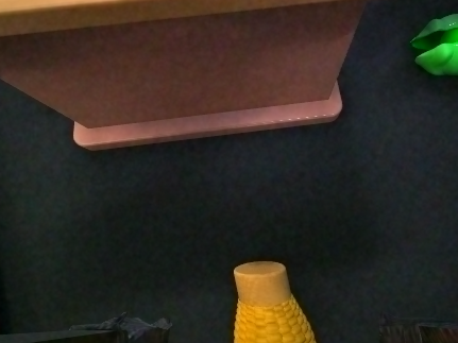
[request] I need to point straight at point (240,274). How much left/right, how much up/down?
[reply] Left 1.4 cm / up 0.8 cm
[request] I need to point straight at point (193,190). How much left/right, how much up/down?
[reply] Left 4.4 cm / up 4.0 cm
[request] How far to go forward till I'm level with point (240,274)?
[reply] 2.8 cm
